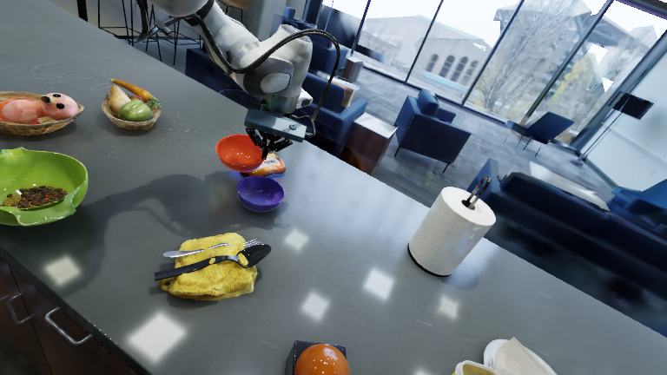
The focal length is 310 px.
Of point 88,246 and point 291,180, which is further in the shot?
point 291,180

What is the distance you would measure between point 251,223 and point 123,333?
1.202 feet

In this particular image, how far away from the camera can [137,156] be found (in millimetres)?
897

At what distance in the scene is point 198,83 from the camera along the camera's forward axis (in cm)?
145.3

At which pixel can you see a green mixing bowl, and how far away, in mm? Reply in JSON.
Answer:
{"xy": [60, 171], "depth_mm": 700}

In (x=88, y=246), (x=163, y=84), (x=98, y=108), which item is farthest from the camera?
(x=163, y=84)

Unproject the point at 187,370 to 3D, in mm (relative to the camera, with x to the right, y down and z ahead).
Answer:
(-243, 304, 508)

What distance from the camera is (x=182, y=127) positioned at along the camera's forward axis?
3.620 feet

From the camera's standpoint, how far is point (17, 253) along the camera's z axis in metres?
0.57

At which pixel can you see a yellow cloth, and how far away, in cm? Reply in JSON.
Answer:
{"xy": [200, 283], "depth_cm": 58.7}

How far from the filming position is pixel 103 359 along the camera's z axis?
663 millimetres

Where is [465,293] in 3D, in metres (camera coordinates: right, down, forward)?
(0.375, 0.303, 0.869)

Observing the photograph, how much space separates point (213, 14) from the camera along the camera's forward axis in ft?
1.84

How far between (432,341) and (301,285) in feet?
1.08

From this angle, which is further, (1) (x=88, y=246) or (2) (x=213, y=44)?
(1) (x=88, y=246)

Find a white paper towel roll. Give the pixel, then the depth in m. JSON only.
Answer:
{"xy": [453, 239], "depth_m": 0.808}

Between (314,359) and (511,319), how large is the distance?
64.8 cm

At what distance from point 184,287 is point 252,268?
0.442ft

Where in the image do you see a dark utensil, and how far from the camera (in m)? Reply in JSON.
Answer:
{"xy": [263, 249], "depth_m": 0.681}

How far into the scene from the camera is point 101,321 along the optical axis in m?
0.53

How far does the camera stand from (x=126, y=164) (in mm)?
856

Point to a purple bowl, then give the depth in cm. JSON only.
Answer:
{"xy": [263, 200], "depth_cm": 91.2}
